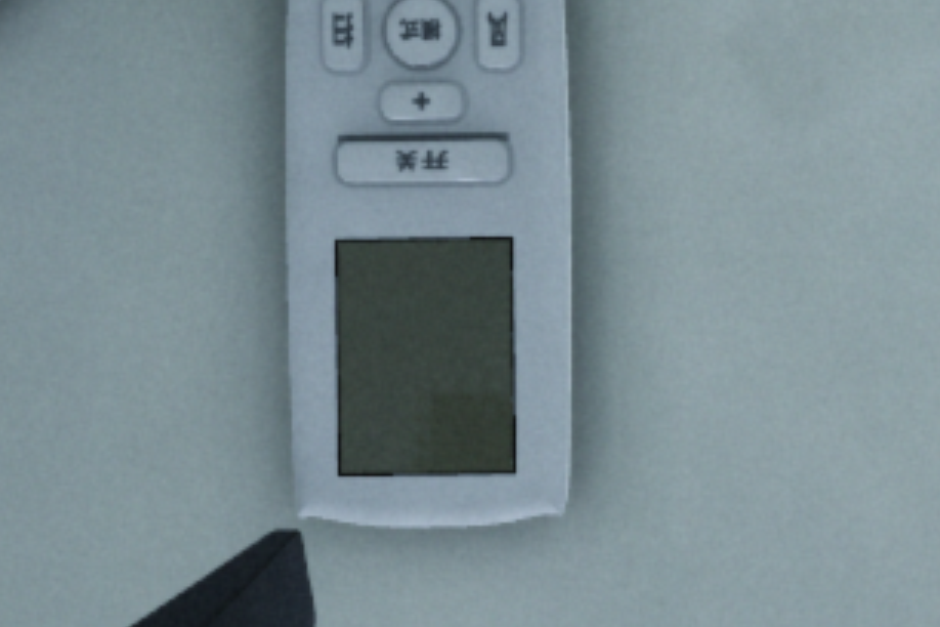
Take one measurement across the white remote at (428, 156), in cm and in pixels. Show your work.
Actual size ≈ 4.8 cm
Endpoints: (286, 156), (570, 156)
Apparent size = 570 - 286 = 284 px
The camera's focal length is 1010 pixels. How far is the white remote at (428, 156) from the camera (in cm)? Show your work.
Depth = focal length · actual size / apparent size = 1010 · 4.8 / 284 = 17.1 cm
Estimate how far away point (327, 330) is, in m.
0.170
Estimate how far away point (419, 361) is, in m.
0.170
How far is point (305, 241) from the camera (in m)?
0.170
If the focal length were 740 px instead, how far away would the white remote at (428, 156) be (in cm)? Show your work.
Depth = focal length · actual size / apparent size = 740 · 4.8 / 284 = 12.5 cm
